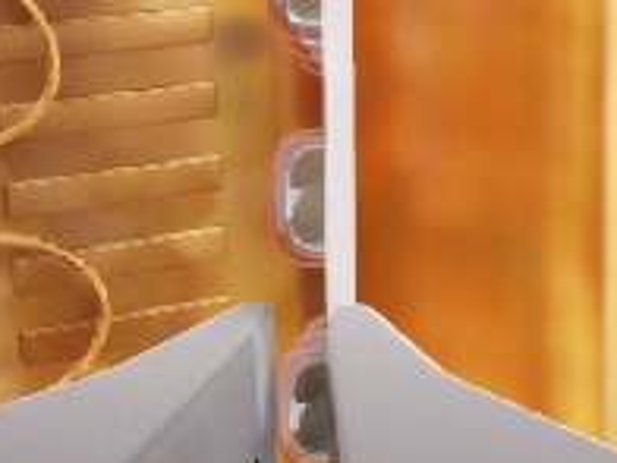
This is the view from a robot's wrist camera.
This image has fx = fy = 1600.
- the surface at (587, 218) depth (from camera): 19 centimeters
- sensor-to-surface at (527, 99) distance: 19 centimeters
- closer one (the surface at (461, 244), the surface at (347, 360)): the surface at (347, 360)
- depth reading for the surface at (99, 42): 21 centimeters
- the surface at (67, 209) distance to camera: 21 centimeters
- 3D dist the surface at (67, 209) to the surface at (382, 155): 4 centimeters
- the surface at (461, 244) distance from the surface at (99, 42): 5 centimeters
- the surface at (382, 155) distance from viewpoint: 22 centimeters
